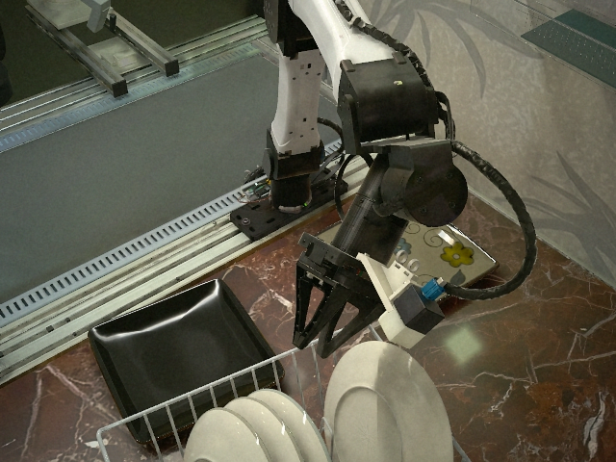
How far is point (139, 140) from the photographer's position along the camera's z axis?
4.361 ft

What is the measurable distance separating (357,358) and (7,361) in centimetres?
47.9

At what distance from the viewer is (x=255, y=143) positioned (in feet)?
4.345

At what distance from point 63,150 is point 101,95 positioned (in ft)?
0.554

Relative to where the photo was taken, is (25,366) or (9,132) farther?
(9,132)

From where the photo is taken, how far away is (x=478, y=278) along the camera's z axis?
104.5 centimetres

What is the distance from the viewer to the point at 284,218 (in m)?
1.152

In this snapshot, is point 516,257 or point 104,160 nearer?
point 516,257

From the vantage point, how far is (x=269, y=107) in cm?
141.1

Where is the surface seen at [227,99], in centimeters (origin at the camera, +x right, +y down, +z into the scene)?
(-15.8, -25.8, 142.9)

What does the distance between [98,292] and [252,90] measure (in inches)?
22.83

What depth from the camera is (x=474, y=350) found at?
3.212 feet

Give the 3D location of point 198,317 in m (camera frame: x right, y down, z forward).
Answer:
(-0.151, 0.119, 1.004)

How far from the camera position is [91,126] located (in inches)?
53.48

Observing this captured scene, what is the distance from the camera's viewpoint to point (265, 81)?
1.480m

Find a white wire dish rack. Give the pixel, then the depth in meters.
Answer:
(100, 431), 0.753 meters

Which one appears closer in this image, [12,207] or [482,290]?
[482,290]

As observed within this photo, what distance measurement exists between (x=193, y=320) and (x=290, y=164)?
26.3 centimetres
